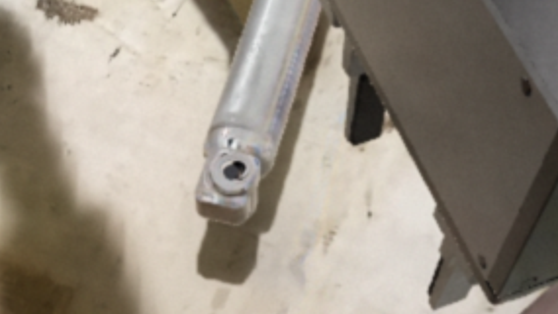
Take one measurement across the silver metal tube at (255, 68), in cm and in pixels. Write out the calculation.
True span ≈ 3.6 cm
Edges: (233, 61), (297, 83)
Span in pixels = sqrt((297 - 233)^2 + (83 - 61)^2) = 68 px
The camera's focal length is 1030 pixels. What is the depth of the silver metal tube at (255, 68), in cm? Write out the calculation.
Depth = focal length * true span / span in pixels = 1030 * 3.6 / 68 = 54.5 cm
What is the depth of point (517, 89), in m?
0.224
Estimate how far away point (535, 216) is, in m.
0.236
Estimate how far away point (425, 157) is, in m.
0.292
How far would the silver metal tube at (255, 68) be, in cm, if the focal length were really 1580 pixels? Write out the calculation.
Depth = focal length * true span / span in pixels = 1580 * 3.6 / 68 = 83.6 cm
